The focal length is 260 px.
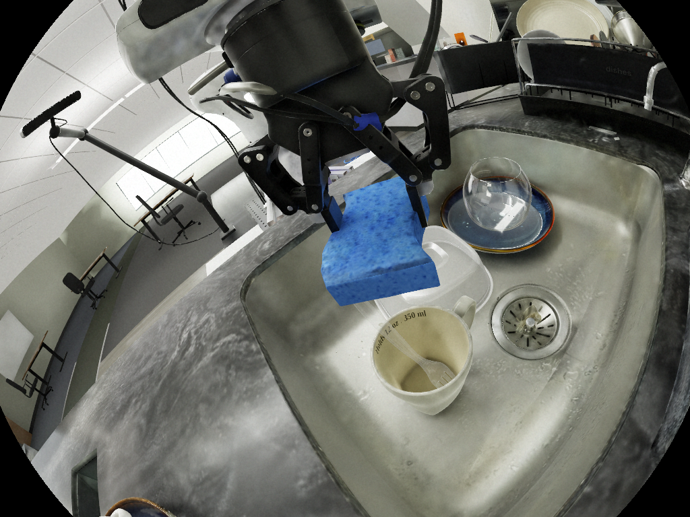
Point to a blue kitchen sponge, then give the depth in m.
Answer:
[370, 239], 0.174 m

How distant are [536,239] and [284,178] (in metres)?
0.377

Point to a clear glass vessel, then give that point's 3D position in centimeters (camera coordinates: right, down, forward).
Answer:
(490,207), at (22.0, -7.7, 34.2)

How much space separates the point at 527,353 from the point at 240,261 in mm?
423

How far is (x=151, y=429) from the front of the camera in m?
0.191

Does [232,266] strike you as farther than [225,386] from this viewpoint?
Yes

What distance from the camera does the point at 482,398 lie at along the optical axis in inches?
9.38

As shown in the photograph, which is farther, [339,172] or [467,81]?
[339,172]

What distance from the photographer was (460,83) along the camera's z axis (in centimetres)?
47.0

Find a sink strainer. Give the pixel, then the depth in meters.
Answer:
(520, 328), 0.295 meters

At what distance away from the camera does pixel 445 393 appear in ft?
0.587

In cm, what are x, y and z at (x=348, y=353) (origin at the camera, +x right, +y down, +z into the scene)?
(0.4, 13.7, 35.7)

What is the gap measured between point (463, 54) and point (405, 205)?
53.6cm

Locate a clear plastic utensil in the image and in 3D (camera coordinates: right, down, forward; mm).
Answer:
(368,312), at (22, 50, 234)

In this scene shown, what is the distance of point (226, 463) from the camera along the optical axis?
0.483 ft

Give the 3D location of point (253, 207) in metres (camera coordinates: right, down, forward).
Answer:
(-0.321, -0.181, 0.859)

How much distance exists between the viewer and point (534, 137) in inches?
13.46

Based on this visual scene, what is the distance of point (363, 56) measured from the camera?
106 mm

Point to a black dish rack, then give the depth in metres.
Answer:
(562,89), 0.417 metres

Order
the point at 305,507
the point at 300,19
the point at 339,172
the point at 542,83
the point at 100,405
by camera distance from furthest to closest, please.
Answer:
the point at 339,172
the point at 542,83
the point at 100,405
the point at 305,507
the point at 300,19

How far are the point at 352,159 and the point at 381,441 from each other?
826mm

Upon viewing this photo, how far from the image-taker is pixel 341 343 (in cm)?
37.4
